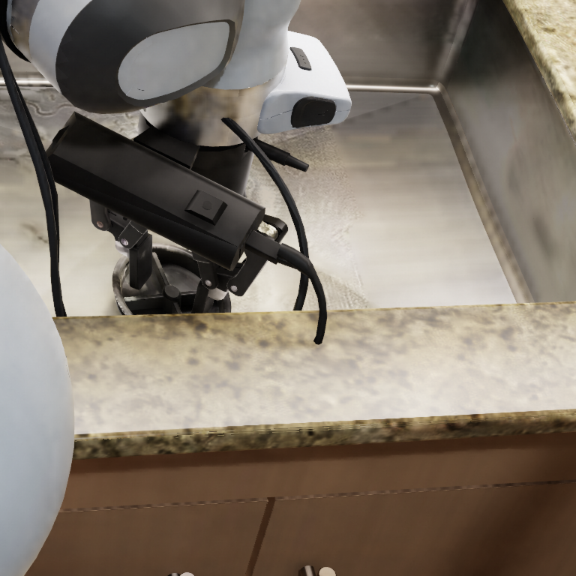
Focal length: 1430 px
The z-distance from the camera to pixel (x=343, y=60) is 124cm.
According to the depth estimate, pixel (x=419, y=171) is 120cm from the camera.
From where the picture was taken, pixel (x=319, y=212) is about 115cm away.
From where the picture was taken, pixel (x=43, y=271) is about 105cm away.
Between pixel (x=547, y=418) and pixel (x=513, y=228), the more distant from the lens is pixel (x=513, y=228).
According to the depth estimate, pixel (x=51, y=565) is 90cm from the camera.
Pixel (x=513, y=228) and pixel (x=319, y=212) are 15cm apart.
